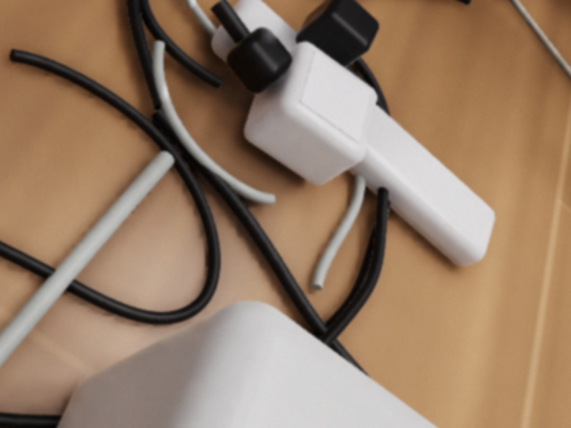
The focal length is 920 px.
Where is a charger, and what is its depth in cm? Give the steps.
Position in the image: (334, 128)
Edges: (282, 163), (349, 70)
Size in pixels = √((349 − 282)² + (163 − 70)²) = 115 px
Real size ≈ 7.4 cm
Depth = focal length × real size / size in pixels = 920 × 7.4 / 115 = 59.2 cm
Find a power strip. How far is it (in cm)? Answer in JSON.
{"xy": [412, 168], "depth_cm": 64.0}
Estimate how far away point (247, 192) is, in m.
0.574
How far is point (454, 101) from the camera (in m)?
0.748
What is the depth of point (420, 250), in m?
0.655
